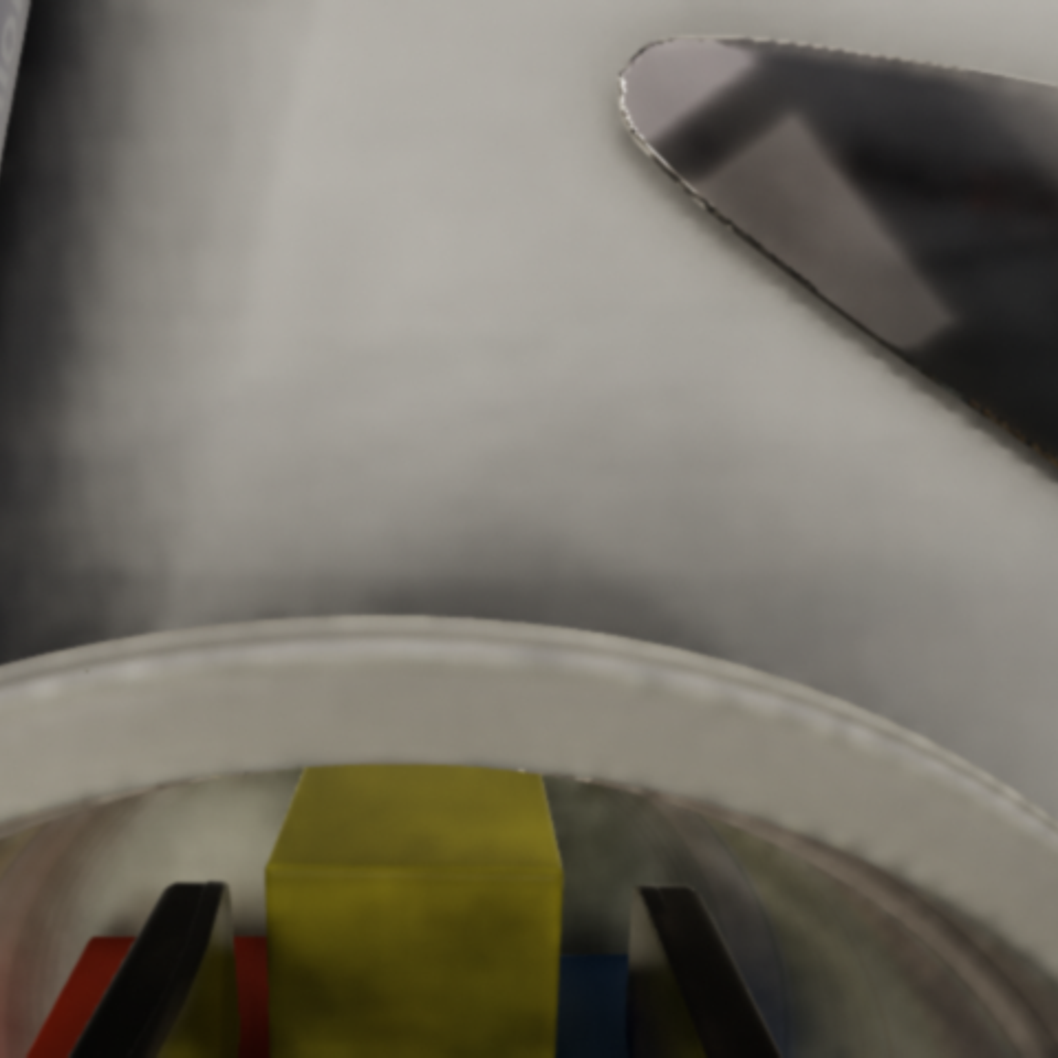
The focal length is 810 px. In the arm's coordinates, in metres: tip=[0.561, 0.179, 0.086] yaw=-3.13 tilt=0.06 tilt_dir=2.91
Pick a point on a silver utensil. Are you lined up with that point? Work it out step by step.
Silver utensil: at (968, 190)
Going straight down, the gripper lands at: (426, 828)
Gap right in the picture ≈ 0.066 m
Gap up in the picture ≈ 0.083 m
Picture right, in the arm's axes = (cos(yaw), sin(yaw)) = (cos(-3.13), sin(-3.13)) = (-1.000, -0.012)
Picture up, in the arm's axes = (-sin(yaw), cos(yaw)) = (0.012, -1.000)
Move = gap right × picture right + gap up × picture up = 0.066 × (-1.000, -0.012) + 0.083 × (0.012, -1.000) = (-0.065, -0.084) m
Goal = tip + move = (0.561, 0.179) + (-0.065, -0.084) = (0.496, 0.095) m
Length of the move = √((-0.065)² + (-0.084)²) = 0.106 m
Lined up (within 0.02 m)? 0.106 ≥ 0.02, so no
